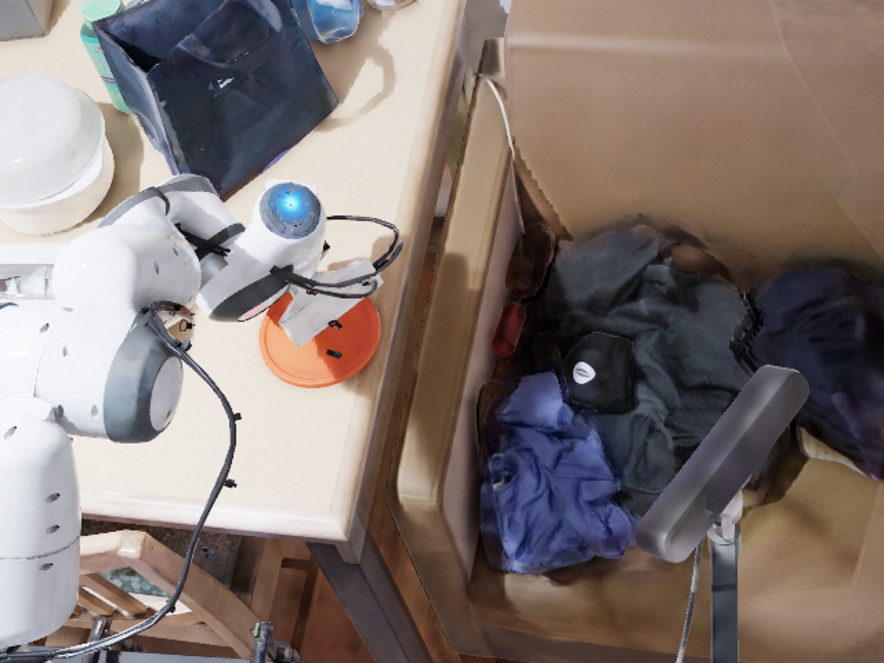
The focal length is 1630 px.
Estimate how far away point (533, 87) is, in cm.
225.3
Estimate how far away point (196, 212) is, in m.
1.811
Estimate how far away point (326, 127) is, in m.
2.275
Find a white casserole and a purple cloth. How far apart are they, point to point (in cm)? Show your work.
White casserole: at (78, 200), depth ≈ 220.9 cm
Purple cloth: at (549, 515), depth ≈ 216.0 cm
Gap in the image plane ≈ 76.3 cm
Depth gap = 220.9 − 216.0 = 4.9 cm
Total distance = √(gap in the image plane² + depth gap²) = √(76.3² + 4.9²) = 76.5 cm
